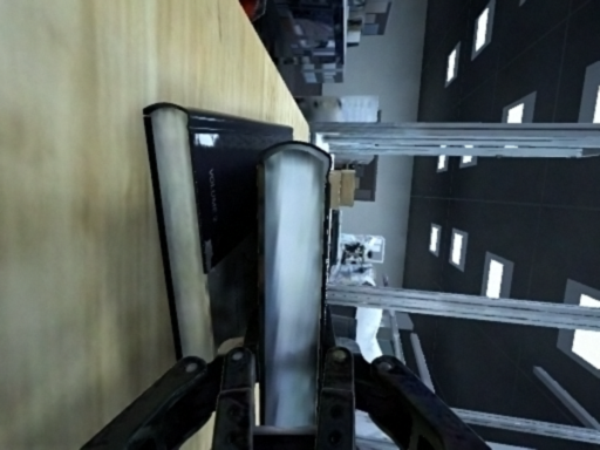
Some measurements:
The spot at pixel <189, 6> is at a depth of 19 centimeters.
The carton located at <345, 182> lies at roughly 154 centimeters from the camera.
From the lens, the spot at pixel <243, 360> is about 12 centimeters away.
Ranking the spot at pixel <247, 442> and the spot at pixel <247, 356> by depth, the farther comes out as the spot at pixel <247, 356>.
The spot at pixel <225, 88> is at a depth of 26 centimeters.
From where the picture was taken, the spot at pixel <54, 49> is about 11 centimeters away.
